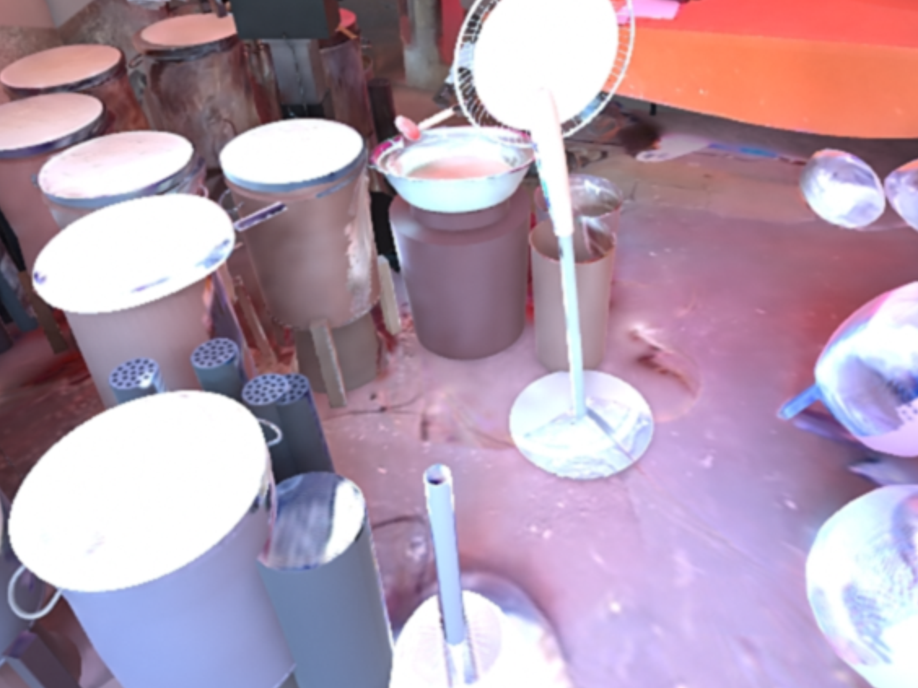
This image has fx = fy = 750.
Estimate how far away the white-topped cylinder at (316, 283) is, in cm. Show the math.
True span ≈ 42.9 cm
Edge pixels: (262, 293), (390, 270)
Span in pixels = √((390 - 262)² + (293 - 270)²) = 130 px
Depth = focal length · true span / span in pixels = 750 · 42.9 / 130 = 247.5 cm
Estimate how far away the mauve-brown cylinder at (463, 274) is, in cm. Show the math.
True span ≈ 41.5 cm
Edge pixels: (402, 279), (527, 270)
Span in pixels = √((527 - 402)² + (279 - 270)²) = 125 px
Depth = focal length · true span / span in pixels = 750 · 41.5 / 125 = 249.0 cm
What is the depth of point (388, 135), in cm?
331.6
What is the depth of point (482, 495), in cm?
213.5
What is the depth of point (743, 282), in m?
2.912
